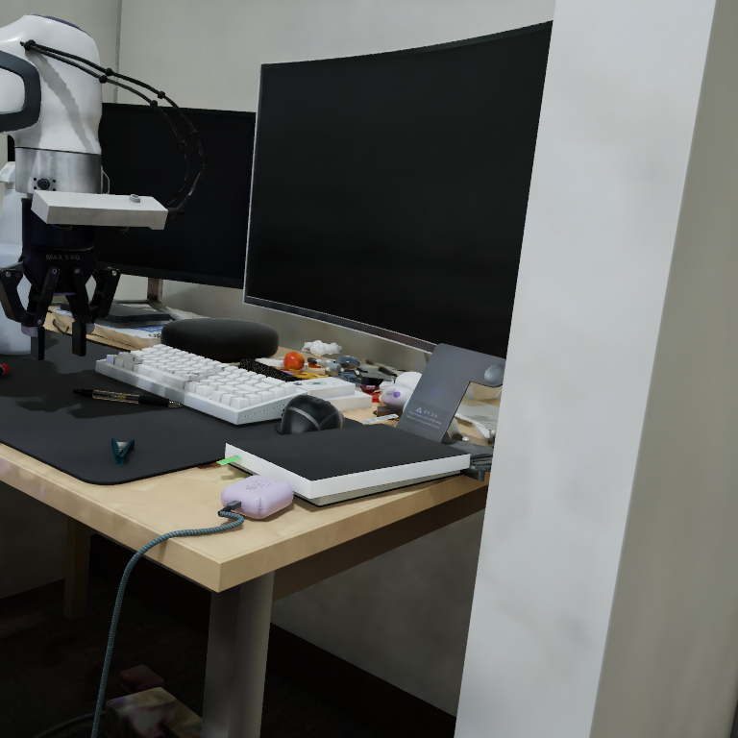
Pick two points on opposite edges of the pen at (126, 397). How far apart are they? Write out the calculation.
True size ≈ 14.2 cm
Opposite edges: (73, 391), (182, 404)
Size in pixels = √((182 − 73)² + (404 − 391)²) = 110 px
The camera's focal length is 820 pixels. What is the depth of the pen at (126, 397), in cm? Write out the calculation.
Depth = focal length × true size ÷ size in pixels = 820 × 14.2 ÷ 110 = 105.9 cm
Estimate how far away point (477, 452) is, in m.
0.938
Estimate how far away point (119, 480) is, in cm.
74.8
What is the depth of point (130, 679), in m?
1.685
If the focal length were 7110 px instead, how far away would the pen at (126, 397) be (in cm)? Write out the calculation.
Depth = focal length × true size ÷ size in pixels = 7110 × 14.2 ÷ 110 = 917.8 cm
